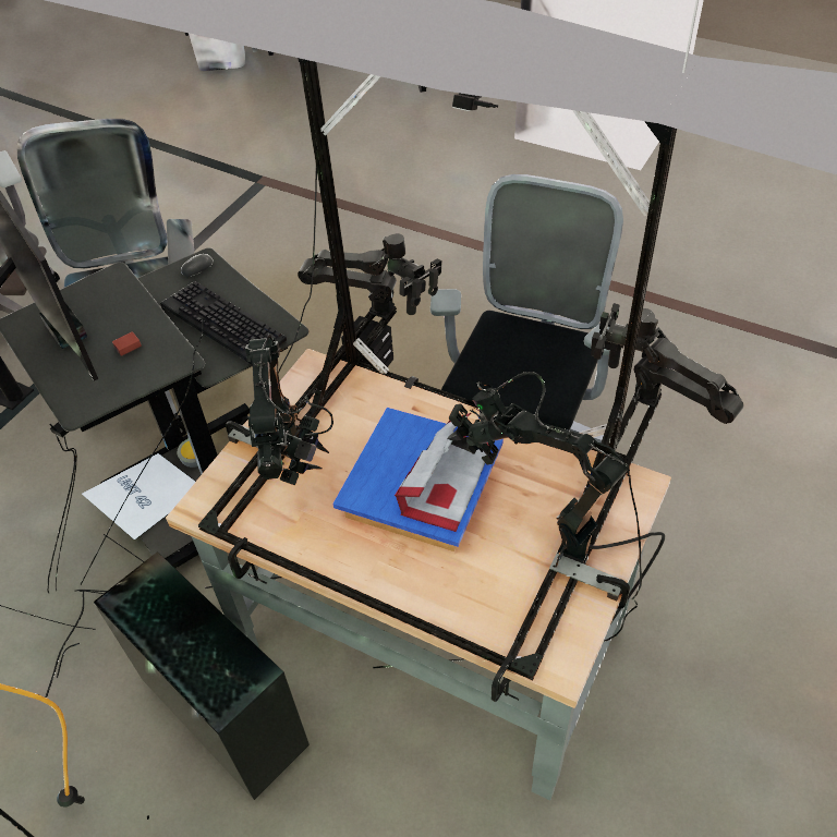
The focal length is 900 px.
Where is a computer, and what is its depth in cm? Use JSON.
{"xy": [241, 681], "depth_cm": 247.5}
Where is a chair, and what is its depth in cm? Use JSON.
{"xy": [113, 165], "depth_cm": 341.6}
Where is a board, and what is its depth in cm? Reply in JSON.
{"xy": [404, 447], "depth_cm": 253.3}
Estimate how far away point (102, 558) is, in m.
3.424
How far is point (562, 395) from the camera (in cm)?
319.6
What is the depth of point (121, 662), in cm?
313.9
